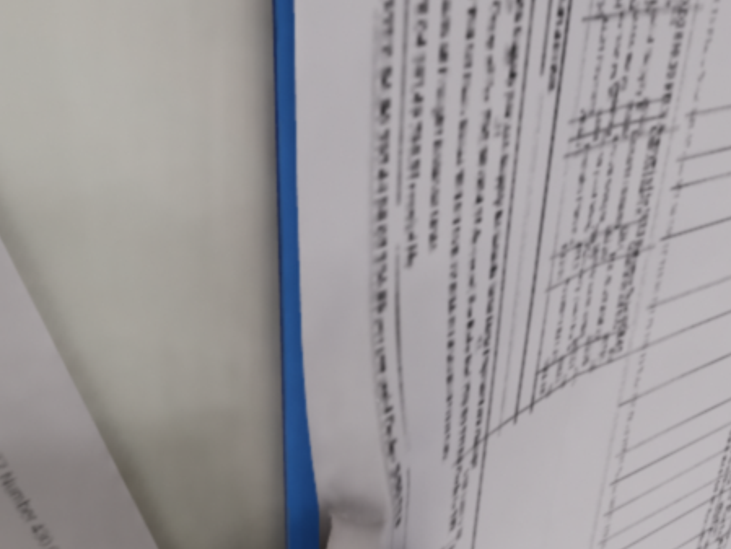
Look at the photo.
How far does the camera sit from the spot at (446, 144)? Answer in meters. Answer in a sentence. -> In this image, the depth of the spot at (446, 144) is roughly 0.103 m.
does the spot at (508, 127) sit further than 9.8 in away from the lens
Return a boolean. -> false
